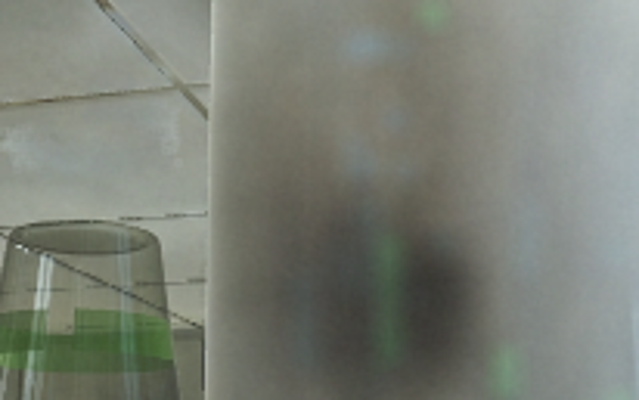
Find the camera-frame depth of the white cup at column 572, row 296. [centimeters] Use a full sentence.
In camera coordinates, the white cup at column 572, row 296 has a depth of 13.4 cm.
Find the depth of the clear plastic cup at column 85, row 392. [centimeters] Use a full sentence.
In camera coordinates, the clear plastic cup at column 85, row 392 has a depth of 33.8 cm.
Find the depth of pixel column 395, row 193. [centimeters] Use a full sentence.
In camera coordinates, pixel column 395, row 193 has a depth of 13.9 cm.
